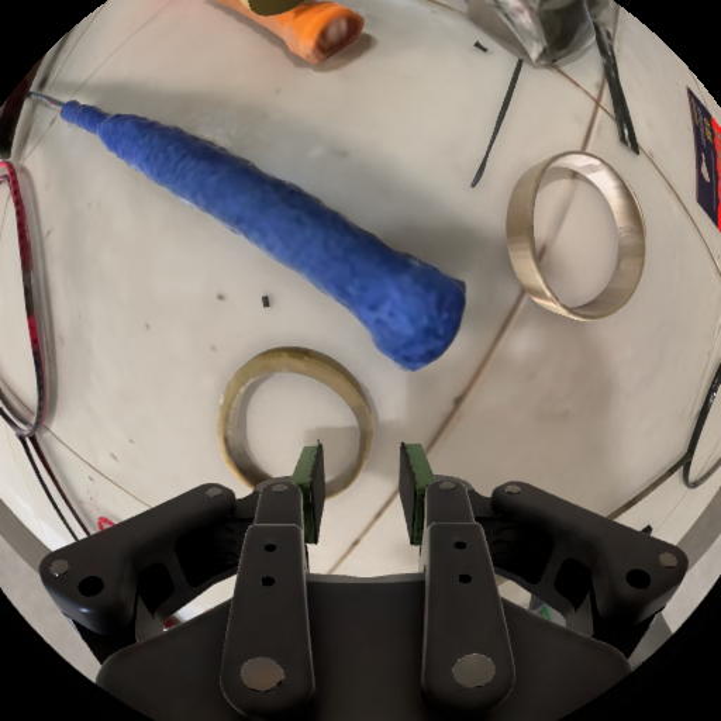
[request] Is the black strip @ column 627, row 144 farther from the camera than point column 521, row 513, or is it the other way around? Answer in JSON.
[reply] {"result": "black strip @ column 627, row 144"}
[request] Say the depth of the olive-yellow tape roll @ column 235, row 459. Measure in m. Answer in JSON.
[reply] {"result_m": 0.151}
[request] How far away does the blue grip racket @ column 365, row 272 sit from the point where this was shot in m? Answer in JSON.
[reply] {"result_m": 0.106}
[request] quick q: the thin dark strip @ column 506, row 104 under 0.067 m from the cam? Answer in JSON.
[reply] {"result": false}
